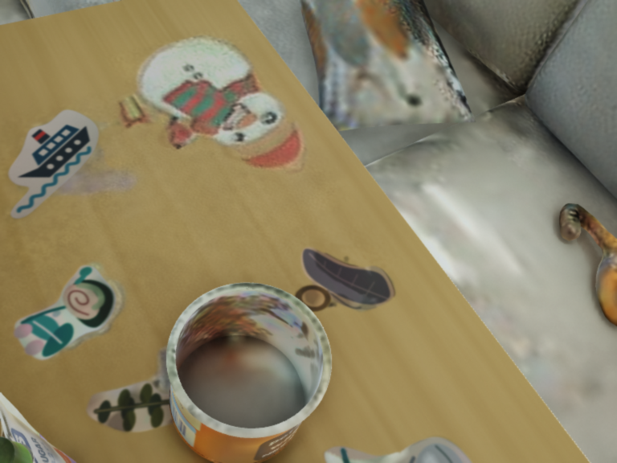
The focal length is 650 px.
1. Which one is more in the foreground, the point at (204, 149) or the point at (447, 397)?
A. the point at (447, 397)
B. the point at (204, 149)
A
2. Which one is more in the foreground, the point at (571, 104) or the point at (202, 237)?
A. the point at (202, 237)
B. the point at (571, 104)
A
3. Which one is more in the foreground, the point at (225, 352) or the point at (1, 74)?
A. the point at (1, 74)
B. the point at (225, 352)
B
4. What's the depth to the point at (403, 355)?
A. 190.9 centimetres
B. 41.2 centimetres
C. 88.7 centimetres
B
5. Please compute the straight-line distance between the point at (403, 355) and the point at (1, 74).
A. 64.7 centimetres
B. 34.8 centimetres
B
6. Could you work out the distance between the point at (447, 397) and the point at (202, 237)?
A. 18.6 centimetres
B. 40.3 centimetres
A
